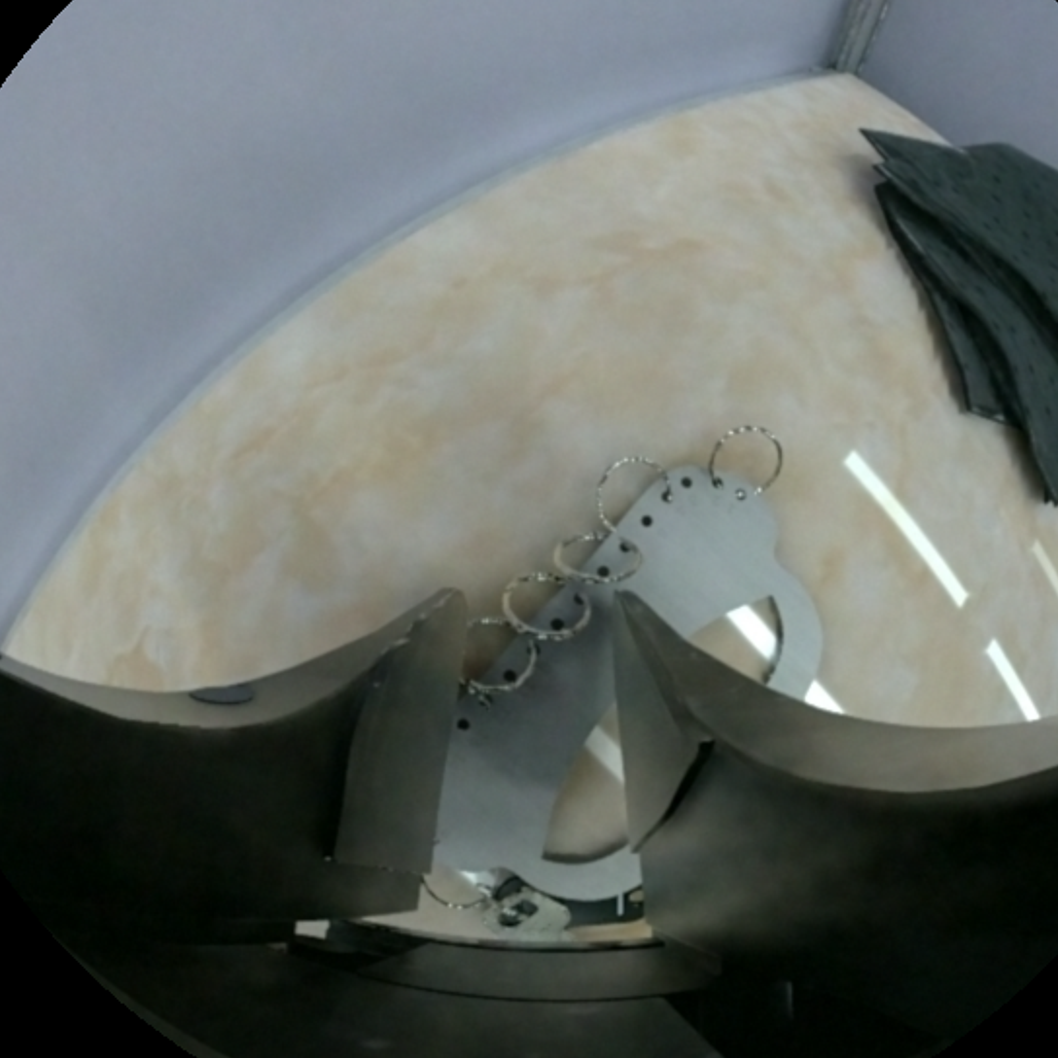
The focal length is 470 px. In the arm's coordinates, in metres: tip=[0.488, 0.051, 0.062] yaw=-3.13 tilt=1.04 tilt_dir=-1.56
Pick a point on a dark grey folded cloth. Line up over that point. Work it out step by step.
Dark grey folded cloth: at (1012, 242)
Spot straight below the gripper: (540, 584)
Error right in the image ~ 0.248 m
Error up in the image ~ 0.154 m
Image right, in the arm's axes = (cos(yaw), sin(yaw)) = (cos(-3.13), sin(-3.13)) = (-1.000, -0.012)
Image up, in the arm's axes = (-sin(yaw), cos(yaw)) = (0.012, -1.000)
Move = error right * image right + error up * image up = 0.248 * (-1.000, -0.012) + 0.154 * (0.012, -1.000) = (-0.246, -0.157) m
New position = tip + move = (0.488, 0.051) + (-0.246, -0.157) = (0.242, -0.106) m
Length of the move = sqrt((-0.246)**2 + (-0.157)**2) = 0.292 m
Already lined up (within 0.02 m)? 0.292 >= 0.02, so no
